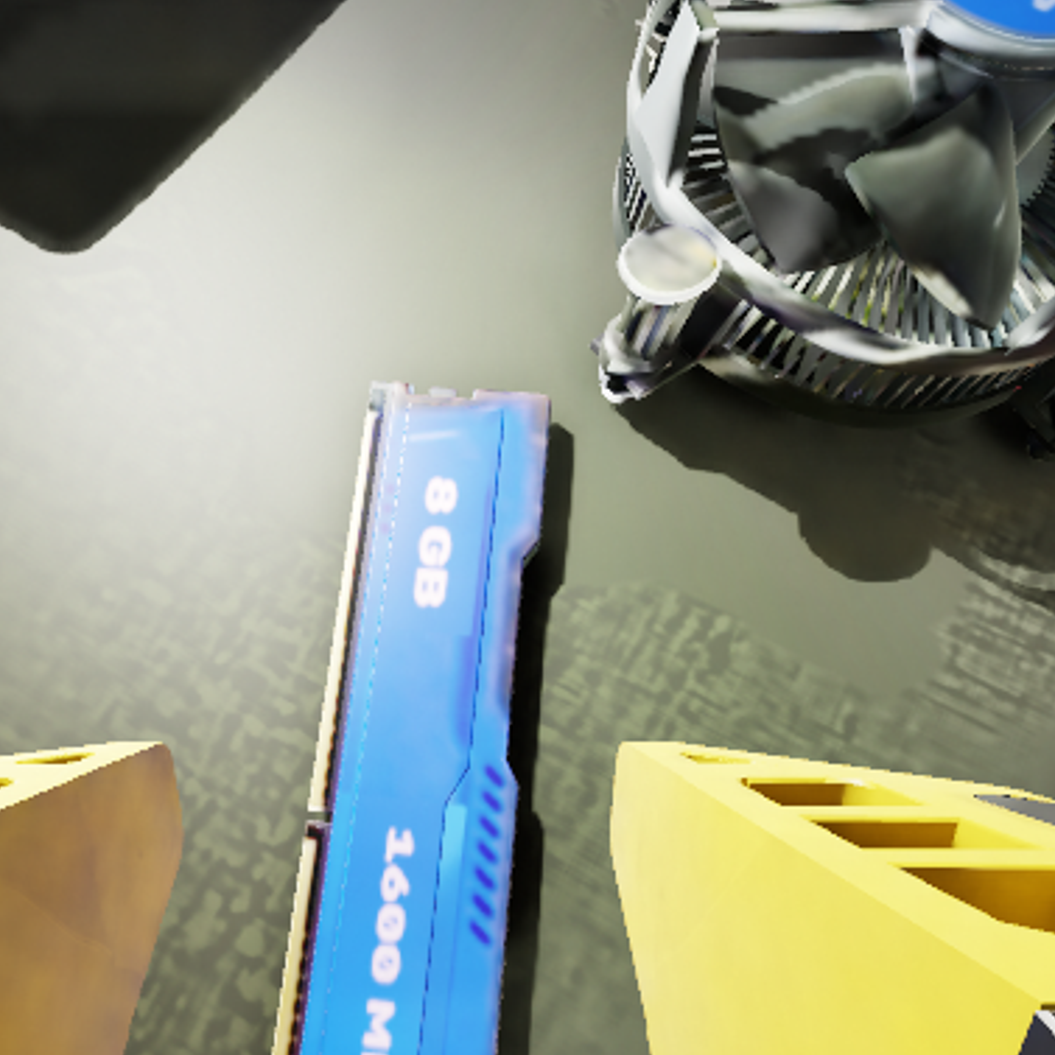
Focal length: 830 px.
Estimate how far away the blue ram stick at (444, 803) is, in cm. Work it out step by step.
Actual size ≈ 3.3 cm
Endpoints: (311, 787), (517, 813)
Size in the image = √((517 - 311)² + (813 - 787)²) = 208 px
Depth = focal length · actual size / size in the image = 830 · 3.3 / 208 = 13.2 cm
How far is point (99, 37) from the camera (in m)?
0.181
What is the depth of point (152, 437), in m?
0.156
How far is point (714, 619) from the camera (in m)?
0.145
